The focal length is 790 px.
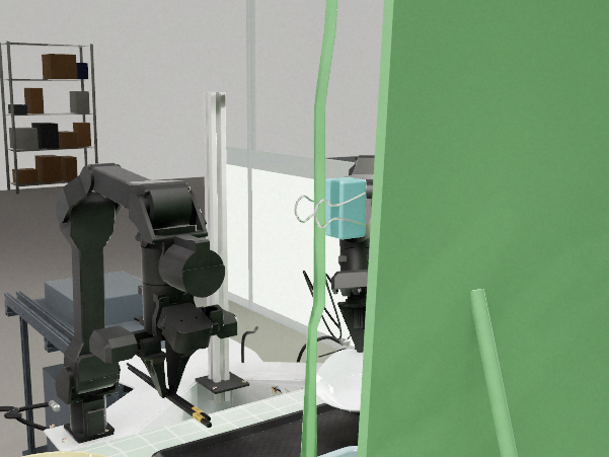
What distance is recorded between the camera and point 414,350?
22.52 inches

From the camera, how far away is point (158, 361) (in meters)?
0.99

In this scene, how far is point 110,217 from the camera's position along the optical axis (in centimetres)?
118.0

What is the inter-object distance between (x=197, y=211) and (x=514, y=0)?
517mm

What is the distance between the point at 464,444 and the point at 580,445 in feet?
0.52

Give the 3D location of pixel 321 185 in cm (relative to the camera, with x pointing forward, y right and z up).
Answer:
(52.3, 1.1, 2.8)

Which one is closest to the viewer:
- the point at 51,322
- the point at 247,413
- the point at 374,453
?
the point at 374,453

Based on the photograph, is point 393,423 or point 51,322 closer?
point 393,423

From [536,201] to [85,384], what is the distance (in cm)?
82.5

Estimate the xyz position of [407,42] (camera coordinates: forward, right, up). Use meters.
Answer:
(0.524, 0.069, 0.124)

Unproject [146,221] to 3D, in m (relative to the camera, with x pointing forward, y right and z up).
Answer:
(0.936, -0.188, 0.008)

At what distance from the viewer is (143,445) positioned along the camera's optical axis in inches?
48.20

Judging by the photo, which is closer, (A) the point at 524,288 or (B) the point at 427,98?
(B) the point at 427,98

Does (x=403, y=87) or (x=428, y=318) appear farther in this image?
(x=428, y=318)

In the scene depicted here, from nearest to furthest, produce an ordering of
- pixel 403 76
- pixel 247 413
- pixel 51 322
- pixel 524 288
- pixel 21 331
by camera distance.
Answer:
1. pixel 403 76
2. pixel 524 288
3. pixel 247 413
4. pixel 51 322
5. pixel 21 331

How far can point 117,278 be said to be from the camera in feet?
7.14

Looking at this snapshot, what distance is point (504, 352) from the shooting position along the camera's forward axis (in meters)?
0.63

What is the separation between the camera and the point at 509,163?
600 mm

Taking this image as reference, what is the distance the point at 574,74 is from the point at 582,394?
28.4 cm

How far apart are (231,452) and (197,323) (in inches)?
12.98

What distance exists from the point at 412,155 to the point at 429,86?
0.05 m

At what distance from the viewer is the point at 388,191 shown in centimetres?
53.4

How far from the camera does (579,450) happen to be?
71.3 centimetres
